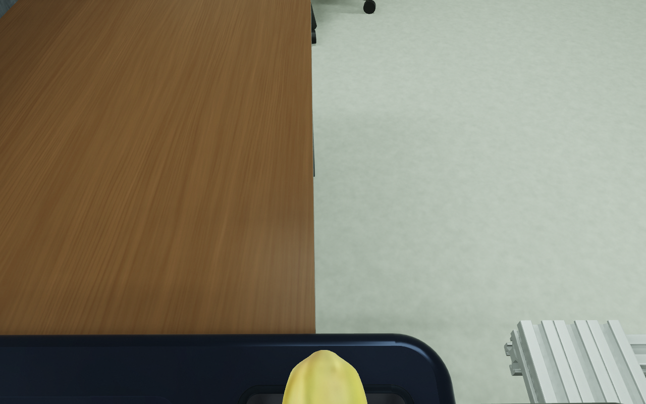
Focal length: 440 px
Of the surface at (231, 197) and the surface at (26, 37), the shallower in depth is the surface at (231, 197).
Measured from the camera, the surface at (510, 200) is one hundred twenty-seven centimetres away.
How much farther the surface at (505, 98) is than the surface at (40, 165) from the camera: one hundred twenty-two centimetres.
